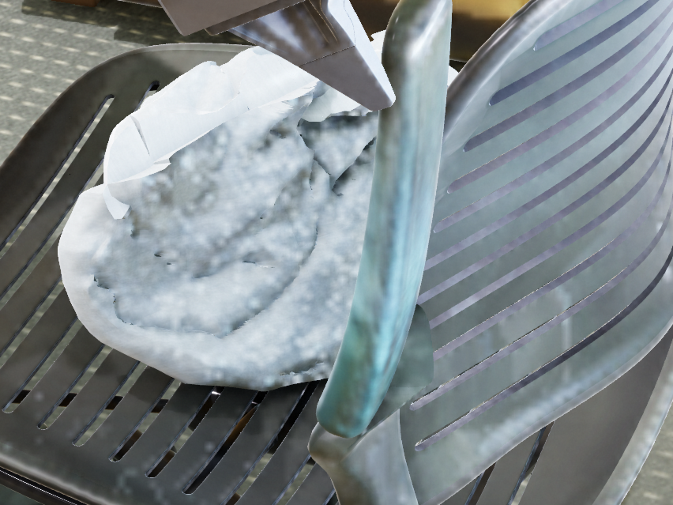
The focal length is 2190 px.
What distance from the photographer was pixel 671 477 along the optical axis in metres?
1.887

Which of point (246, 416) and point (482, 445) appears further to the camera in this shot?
point (246, 416)

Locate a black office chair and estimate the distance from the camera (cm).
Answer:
(449,235), 105.0 cm

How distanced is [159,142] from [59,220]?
20.5cm

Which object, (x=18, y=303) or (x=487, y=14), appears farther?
(x=487, y=14)

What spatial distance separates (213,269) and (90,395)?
0.363 feet

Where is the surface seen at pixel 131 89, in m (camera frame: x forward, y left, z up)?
(1.549, 0.145, 0.115)

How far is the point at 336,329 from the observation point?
1350 mm

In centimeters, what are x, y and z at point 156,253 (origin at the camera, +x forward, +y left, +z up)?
(130.4, 10.8, 0.0)

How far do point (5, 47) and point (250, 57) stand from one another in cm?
111.8

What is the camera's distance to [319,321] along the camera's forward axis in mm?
1346

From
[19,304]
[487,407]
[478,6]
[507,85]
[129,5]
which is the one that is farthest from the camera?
[129,5]

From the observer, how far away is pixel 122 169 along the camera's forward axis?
1.268 meters

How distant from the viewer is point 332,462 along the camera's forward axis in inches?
40.56

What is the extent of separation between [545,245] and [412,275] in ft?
0.630

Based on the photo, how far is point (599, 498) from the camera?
49.56 inches

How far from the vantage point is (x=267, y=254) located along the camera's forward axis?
1318mm

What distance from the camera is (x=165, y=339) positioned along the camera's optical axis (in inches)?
51.98
